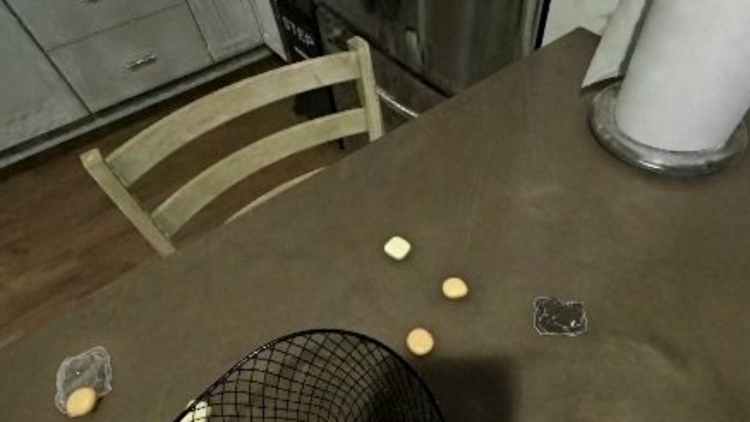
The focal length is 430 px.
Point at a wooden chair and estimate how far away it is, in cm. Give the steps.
Location: (139, 151)
Opposite edges: (119, 207), (375, 85)
Apparent size = sqrt((375 - 119)^2 + (207 - 85)^2) = 284 px
True size ≈ 42.0 cm
Distance = focal length * true size / apparent size = 430 * 42.0 / 284 = 63.6 cm
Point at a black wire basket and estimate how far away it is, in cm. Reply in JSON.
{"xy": [357, 335], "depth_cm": 28.9}
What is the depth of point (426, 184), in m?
0.523
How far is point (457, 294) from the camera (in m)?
0.418
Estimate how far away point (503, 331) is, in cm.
40.3
